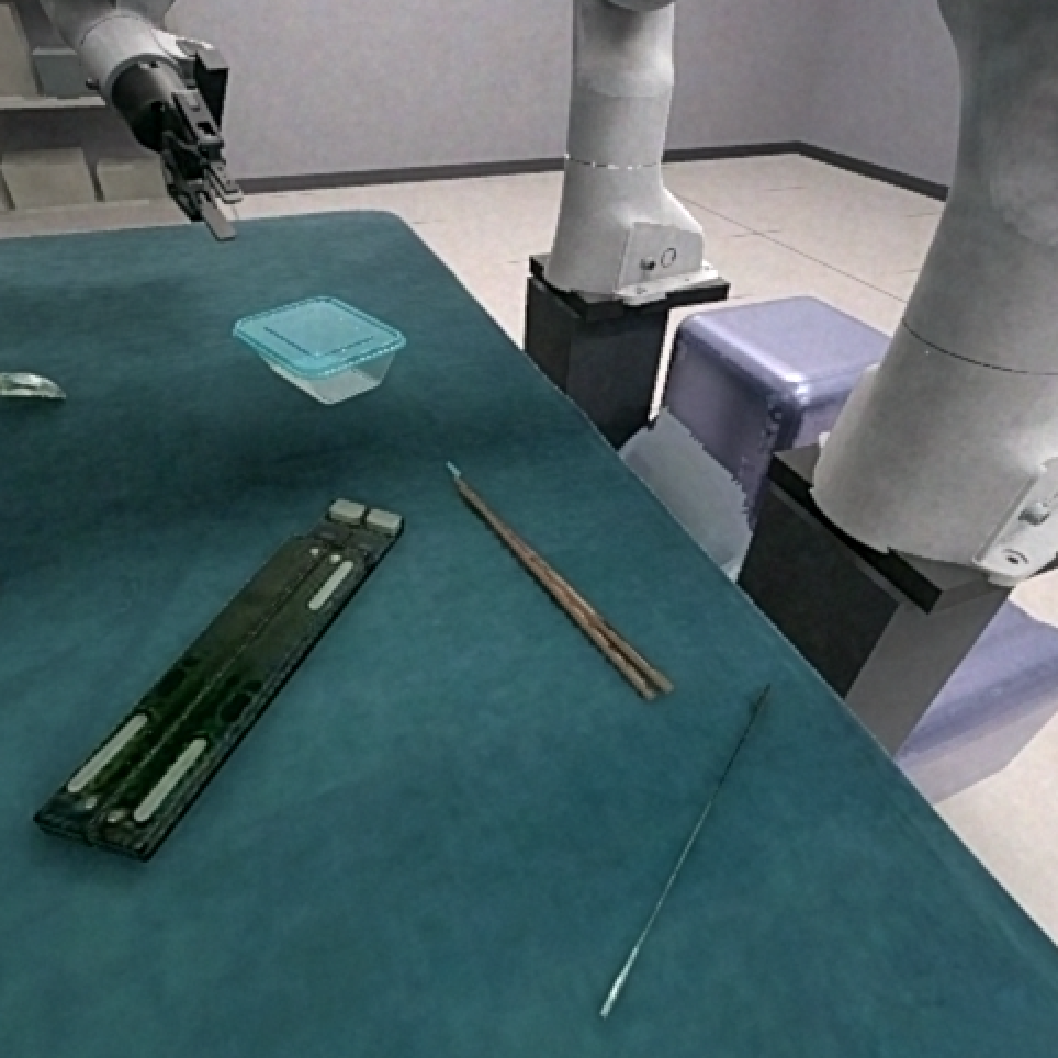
Operator: What is the true length of the long dark flat slab, not its size in pixels in centimeters? Number only.
Robot: 26.1
Operator: The silver utensil at column 34, row 383 or the long dark flat slab, farther from camera?
Robot: silver utensil
Operator: Roughly how far is the clear plastic container at column 376, row 374 from the long dark flat slab at column 323, row 578 in the actual scene in centimeters? Number only.
Robot: 27.2
Operator: How far off is the brown sticks from whoever took this picture in centimeters? Number only.
Robot: 44.7
